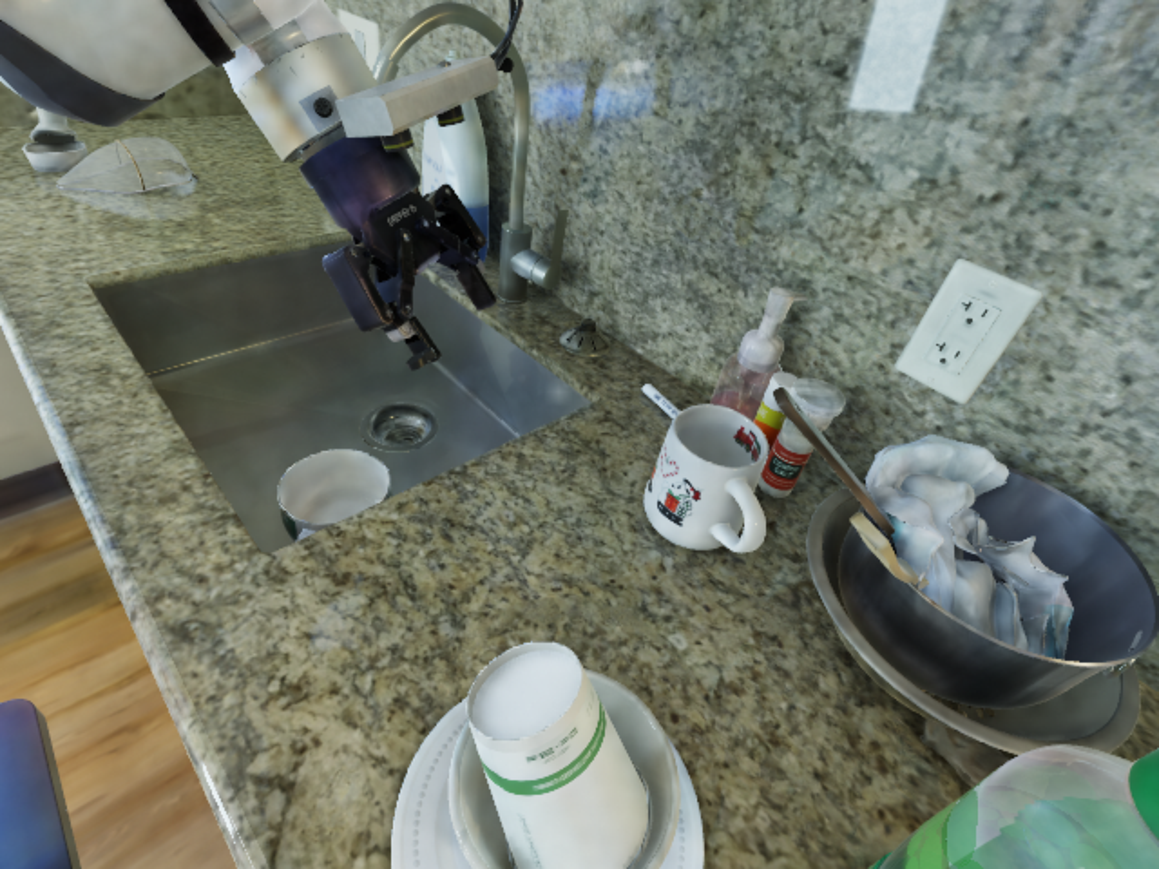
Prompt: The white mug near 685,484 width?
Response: From the image, the width of the white mug near 685,484 is estimated at 99 mm.

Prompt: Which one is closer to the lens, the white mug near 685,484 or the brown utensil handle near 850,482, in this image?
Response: Of the white mug near 685,484 and the brown utensil handle near 850,482, the camera is closer to the brown utensil handle.

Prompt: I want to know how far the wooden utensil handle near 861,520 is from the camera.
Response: Measured from the camera, the wooden utensil handle near 861,520 is 340 mm away.

